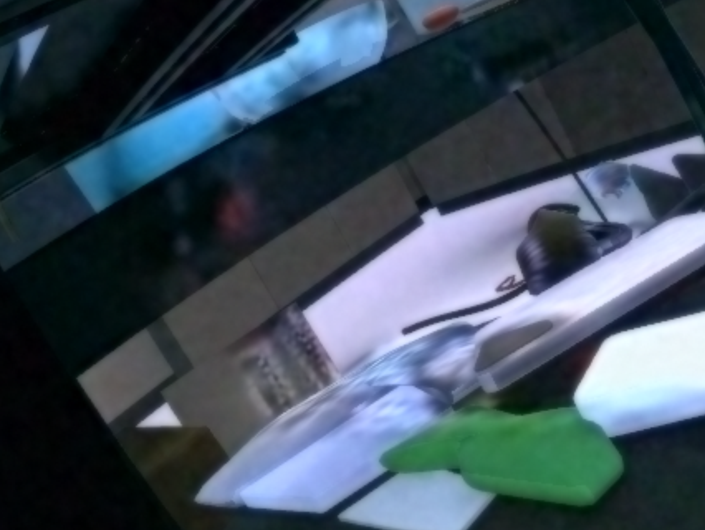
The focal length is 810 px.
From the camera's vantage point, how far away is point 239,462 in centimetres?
36.5

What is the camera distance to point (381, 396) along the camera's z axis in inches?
13.63

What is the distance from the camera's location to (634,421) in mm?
211

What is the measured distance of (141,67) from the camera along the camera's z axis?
251mm

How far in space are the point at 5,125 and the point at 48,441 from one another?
0.13m

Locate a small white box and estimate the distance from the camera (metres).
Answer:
[649,376], 0.206 metres

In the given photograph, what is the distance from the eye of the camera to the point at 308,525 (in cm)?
27.9

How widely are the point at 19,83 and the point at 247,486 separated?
0.18 meters

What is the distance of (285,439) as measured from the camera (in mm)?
346

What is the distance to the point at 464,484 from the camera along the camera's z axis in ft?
0.79

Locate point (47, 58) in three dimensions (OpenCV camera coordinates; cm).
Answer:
(-9.4, -6.3, 23.1)

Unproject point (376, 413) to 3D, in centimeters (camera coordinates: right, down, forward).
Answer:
(0.9, 6.0, 32.4)

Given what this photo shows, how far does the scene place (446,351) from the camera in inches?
13.01

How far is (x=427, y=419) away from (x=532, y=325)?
0.171ft

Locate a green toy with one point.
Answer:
(570, 466)
